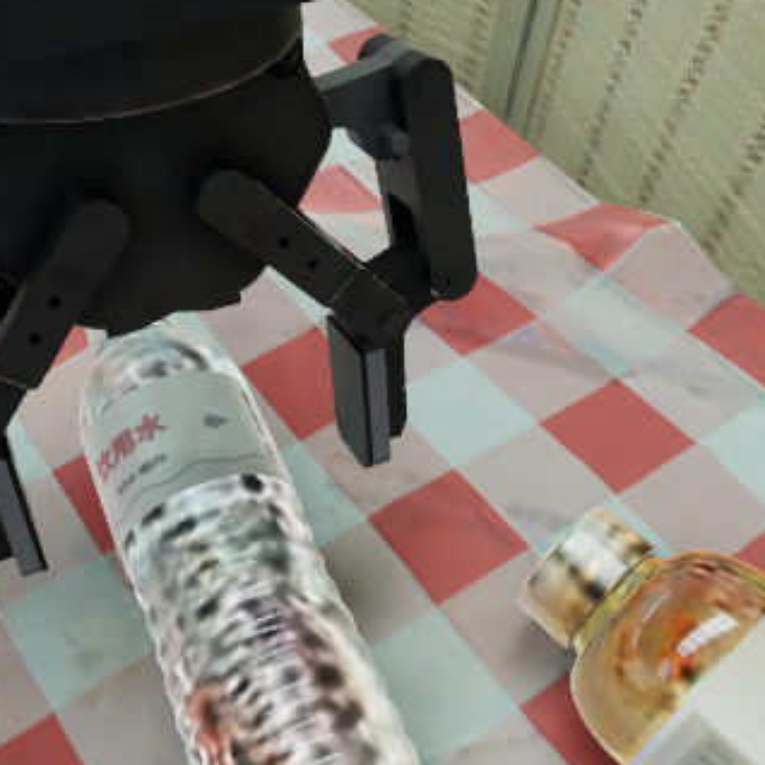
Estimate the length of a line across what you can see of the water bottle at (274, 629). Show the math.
Real size ≈ 5.2 cm
Edge pixels: (163, 671), (343, 604)
Size in pixels = √((343 - 163)² + (671 - 604)²) = 192 px
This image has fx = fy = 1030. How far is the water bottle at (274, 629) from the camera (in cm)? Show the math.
Distance from the camera = focal length × real size / size in pixels = 1030 × 5.2 / 192 = 27.9 cm
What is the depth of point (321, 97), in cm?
21.4
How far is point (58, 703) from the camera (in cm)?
31.3
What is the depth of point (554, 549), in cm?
28.9
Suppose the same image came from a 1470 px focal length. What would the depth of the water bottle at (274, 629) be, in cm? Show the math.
Distance from the camera = focal length × real size / size in pixels = 1470 × 5.2 / 192 = 39.8 cm
